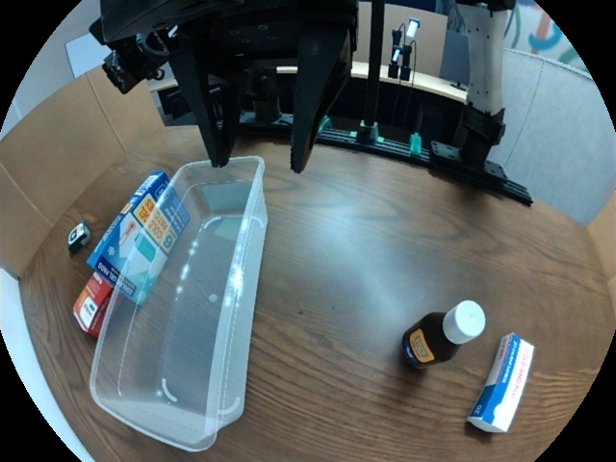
From where this photo was taken, how far away is the clear plastic container at (166, 392)?
A. 9.9 centimeters B. 3.1 centimeters C. 5.6 centimeters D. 17.5 centimeters
D
The small dark green box at (74, 237) is less than 20 centimeters from camera, true?
A. No B. Yes
A
the depth at the dark bottle at (433, 341)?
A. 25.3 centimeters B. 15.0 centimeters
B
Tell me whether the surface at (375, 11) is closer to the camera than the white box at (500, 392).
A. Yes B. No
B
How far do you reckon the white box at (500, 392) is from the clear plastic container at (166, 392)?
A. 22.2 centimeters B. 38.2 centimeters
B
Which sits in front relative to the camera, the surface at (210, 123) or the surface at (491, 236)?
A. the surface at (491, 236) B. the surface at (210, 123)
B
Give me the depth of the surface at (509, 247).
A. 5.6 centimeters B. 16.6 centimeters C. 28.6 centimeters D. 9.7 centimeters
C
